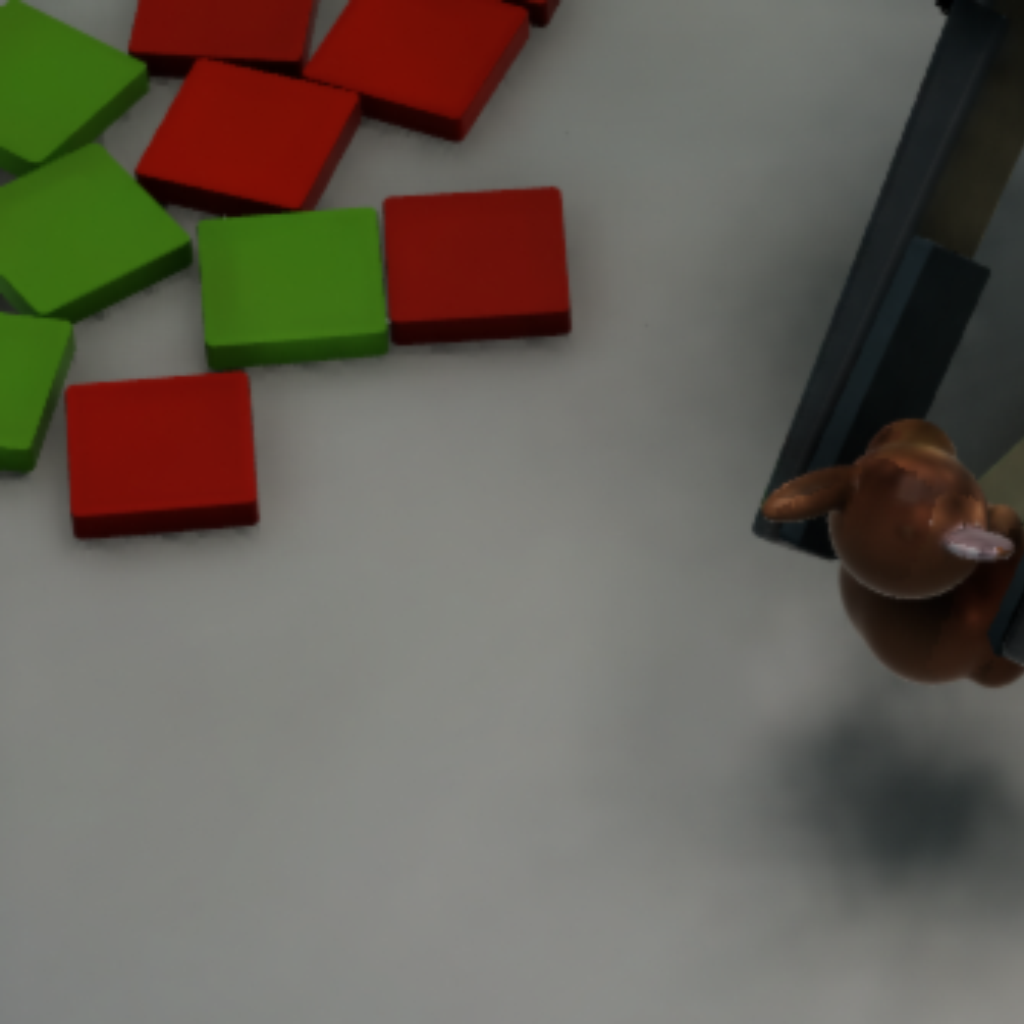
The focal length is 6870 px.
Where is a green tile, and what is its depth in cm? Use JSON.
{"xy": [301, 258], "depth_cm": 97.7}
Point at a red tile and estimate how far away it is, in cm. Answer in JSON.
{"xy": [285, 151], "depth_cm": 99.1}
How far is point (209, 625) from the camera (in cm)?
93.9
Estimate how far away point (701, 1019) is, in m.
0.897
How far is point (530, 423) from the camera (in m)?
0.965
